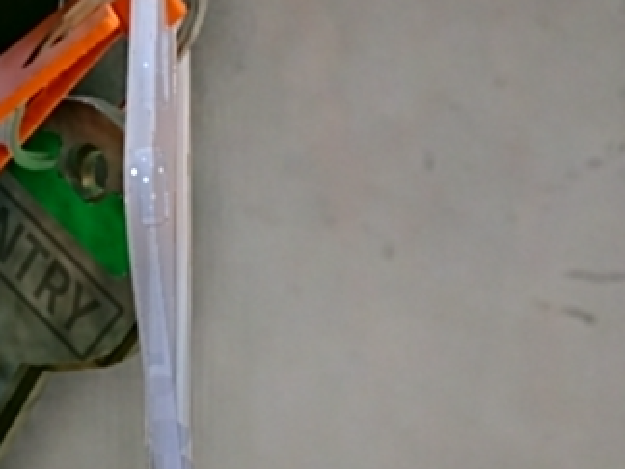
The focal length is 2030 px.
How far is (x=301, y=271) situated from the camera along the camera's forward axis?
8.16 inches

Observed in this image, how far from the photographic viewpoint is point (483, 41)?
192 mm

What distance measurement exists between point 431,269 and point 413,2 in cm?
3.0

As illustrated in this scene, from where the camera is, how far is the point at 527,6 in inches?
7.49

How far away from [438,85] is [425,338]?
3.0 cm

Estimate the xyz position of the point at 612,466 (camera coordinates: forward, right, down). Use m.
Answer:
(0.219, 0.032, 0.025)

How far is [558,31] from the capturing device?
192 millimetres

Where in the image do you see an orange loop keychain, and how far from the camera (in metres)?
[107, 286], 0.178 metres

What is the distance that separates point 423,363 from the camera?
0.213 meters

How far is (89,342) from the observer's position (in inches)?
7.07

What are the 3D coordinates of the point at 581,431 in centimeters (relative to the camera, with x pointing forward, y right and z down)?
(21.7, 2.8, 2.1)

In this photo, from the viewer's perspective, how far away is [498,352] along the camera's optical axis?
0.212 m

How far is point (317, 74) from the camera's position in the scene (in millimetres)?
195
